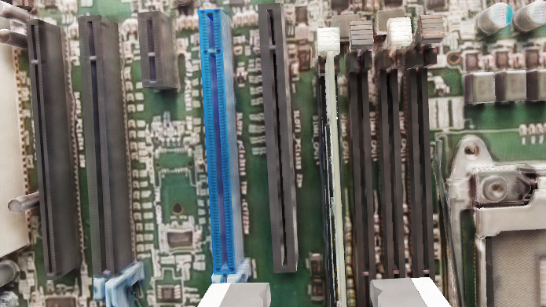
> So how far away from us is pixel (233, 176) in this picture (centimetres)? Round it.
12 centimetres.
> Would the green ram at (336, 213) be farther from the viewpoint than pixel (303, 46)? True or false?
False.
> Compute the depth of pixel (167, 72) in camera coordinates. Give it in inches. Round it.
4 inches.
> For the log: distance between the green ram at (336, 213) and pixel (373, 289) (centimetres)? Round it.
2 centimetres.
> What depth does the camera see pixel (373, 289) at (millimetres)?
80 millimetres.
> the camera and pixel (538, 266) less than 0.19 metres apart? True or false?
True.
